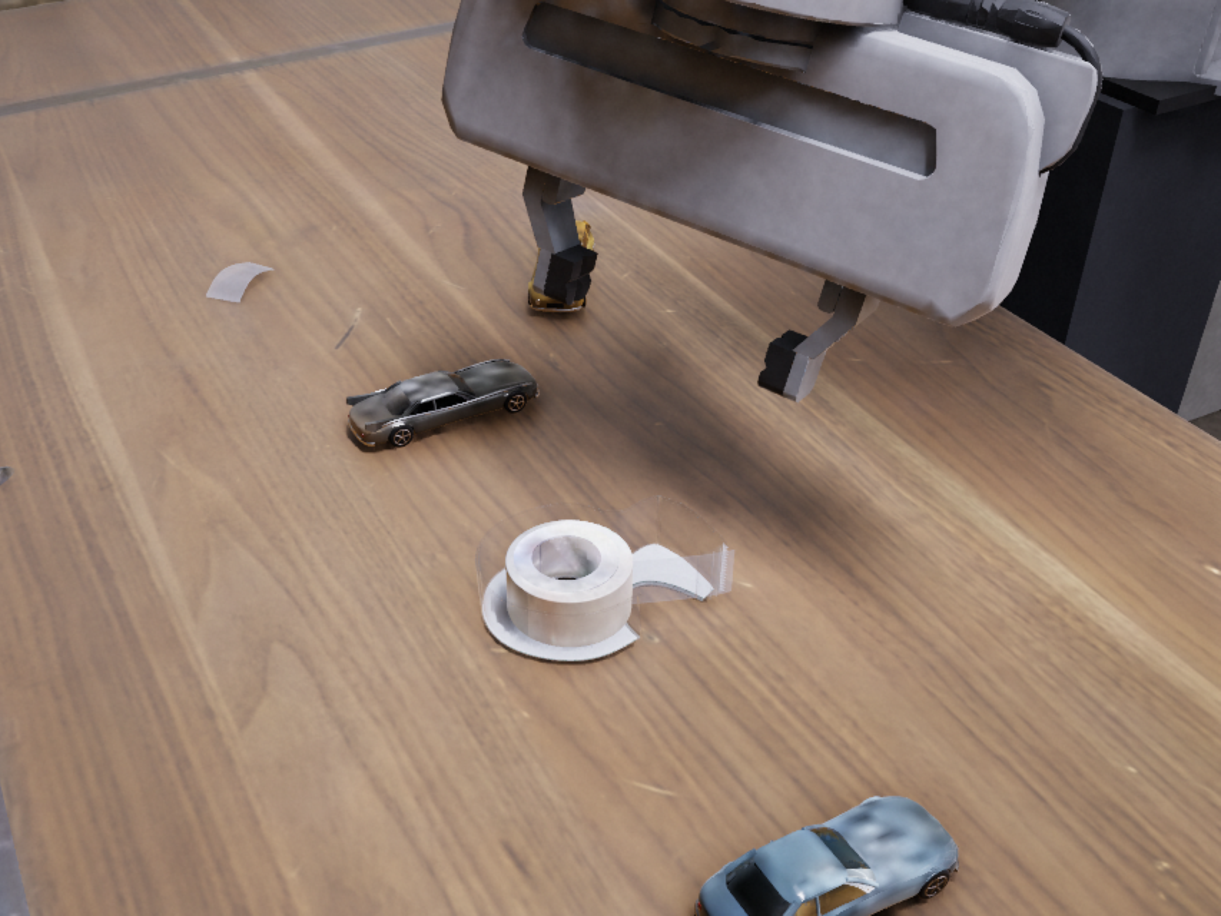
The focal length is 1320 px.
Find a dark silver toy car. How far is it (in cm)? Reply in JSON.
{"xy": [447, 401], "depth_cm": 53.5}
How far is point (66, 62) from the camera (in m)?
0.932
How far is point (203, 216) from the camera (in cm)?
71.7
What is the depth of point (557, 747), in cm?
40.2
